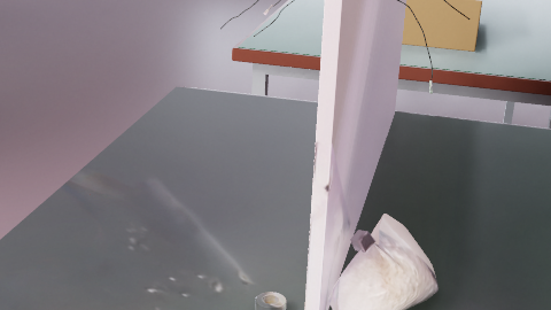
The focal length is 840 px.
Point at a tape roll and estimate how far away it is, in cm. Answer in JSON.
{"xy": [263, 308], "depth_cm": 111.4}
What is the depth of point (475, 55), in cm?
250.2
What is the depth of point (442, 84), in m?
2.406
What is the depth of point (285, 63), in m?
2.405
